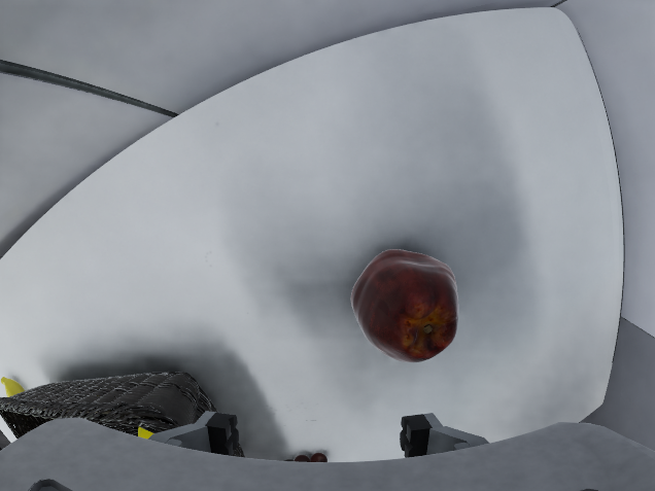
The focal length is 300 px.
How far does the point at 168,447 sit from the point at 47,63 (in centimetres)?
14.5

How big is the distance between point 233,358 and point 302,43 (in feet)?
0.853

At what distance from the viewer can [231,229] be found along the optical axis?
220 millimetres

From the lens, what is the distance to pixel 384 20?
18.2cm

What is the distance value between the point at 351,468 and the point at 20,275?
388 mm

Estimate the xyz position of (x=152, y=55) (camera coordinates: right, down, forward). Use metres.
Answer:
(-0.084, -0.092, 0.109)

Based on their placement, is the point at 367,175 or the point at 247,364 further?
the point at 247,364

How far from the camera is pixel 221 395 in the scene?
26.0 centimetres

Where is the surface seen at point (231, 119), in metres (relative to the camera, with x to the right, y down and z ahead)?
(-0.069, -0.091, 0.200)

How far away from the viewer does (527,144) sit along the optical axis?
212 mm

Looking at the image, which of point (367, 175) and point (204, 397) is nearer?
point (367, 175)

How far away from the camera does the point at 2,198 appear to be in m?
0.134

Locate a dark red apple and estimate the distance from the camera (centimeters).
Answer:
(414, 286), 16.1 centimeters

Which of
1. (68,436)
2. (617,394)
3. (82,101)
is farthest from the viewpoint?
(617,394)

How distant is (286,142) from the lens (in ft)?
0.677

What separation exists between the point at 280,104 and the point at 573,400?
1.719ft

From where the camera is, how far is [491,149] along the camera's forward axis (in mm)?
213

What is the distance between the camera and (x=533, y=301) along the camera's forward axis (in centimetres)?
25.1
